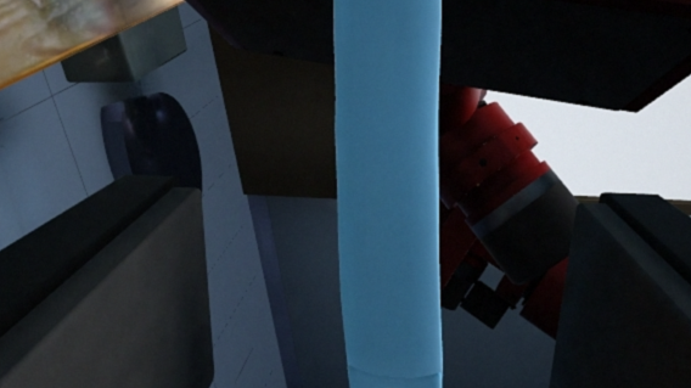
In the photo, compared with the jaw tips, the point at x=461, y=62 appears higher.
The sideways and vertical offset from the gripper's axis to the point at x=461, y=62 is 2.3 centimetres to the right and 1.5 centimetres up.
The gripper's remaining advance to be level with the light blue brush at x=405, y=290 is 1.2 centimetres.
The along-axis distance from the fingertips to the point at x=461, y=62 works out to 12.0 centimetres.
